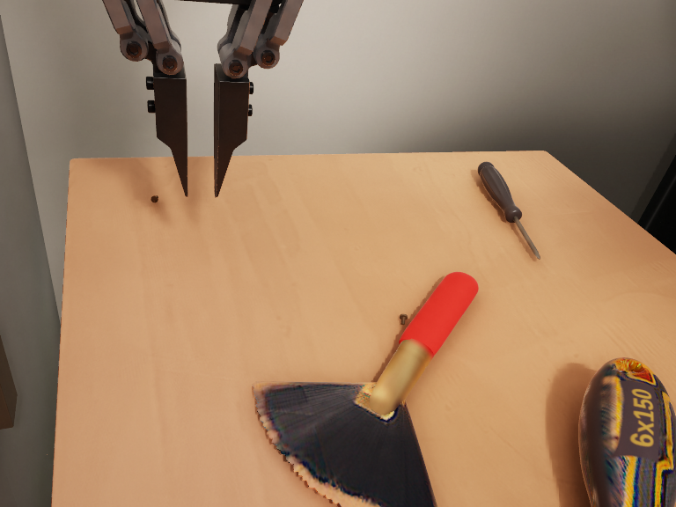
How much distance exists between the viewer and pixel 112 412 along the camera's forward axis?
0.217m

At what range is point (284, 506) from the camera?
19.8cm

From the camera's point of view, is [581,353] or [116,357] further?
[581,353]

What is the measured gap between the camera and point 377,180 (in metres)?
0.399

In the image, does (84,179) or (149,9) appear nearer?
(149,9)

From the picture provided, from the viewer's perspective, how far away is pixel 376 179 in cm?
39.9

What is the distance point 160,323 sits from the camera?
25.8cm

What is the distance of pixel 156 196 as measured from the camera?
332 mm

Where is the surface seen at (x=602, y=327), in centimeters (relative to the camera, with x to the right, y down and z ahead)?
(14.3, 4.0, 30.4)

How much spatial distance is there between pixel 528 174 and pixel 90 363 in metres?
0.345

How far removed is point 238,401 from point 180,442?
2.8cm

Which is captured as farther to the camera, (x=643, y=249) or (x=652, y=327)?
(x=643, y=249)

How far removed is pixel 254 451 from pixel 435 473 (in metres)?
0.070

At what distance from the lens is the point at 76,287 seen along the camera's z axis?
268mm

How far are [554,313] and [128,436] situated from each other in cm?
22.2

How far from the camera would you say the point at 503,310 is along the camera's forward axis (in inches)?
11.94

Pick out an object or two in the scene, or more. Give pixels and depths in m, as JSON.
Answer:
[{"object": "red-handled black brush", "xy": [361, 451], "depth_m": 0.213}, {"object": "small black screwdriver", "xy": [501, 197], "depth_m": 0.384}]

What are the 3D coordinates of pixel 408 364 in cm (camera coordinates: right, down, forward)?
(3.1, 4.9, 24.7)
